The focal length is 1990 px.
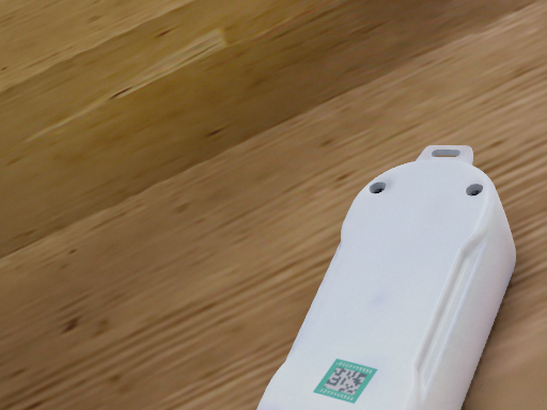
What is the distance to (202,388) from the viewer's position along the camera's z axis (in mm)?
674

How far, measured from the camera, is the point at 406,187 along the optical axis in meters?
0.66

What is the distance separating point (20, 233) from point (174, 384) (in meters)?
0.12

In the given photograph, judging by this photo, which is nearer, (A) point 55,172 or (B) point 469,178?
(B) point 469,178

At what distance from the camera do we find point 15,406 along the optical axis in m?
0.70

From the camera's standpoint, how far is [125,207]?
0.76 metres

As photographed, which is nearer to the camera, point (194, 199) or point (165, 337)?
point (165, 337)

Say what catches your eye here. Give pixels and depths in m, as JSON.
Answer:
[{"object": "white power strip", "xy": [452, 282], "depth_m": 0.627}]

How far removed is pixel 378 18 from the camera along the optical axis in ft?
2.61

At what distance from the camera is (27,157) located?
2.646 feet

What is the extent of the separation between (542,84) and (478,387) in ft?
0.48

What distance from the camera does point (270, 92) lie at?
2.572 ft

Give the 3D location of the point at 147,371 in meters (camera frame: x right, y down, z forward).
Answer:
(-0.043, 0.058, 0.689)

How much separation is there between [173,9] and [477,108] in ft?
0.56

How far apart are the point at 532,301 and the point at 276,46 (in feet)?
0.65

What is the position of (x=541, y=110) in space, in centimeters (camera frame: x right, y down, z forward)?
(9.7, -3.4, 72.2)

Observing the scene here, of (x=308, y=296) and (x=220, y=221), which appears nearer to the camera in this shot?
(x=308, y=296)

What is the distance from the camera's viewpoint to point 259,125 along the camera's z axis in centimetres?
77.1
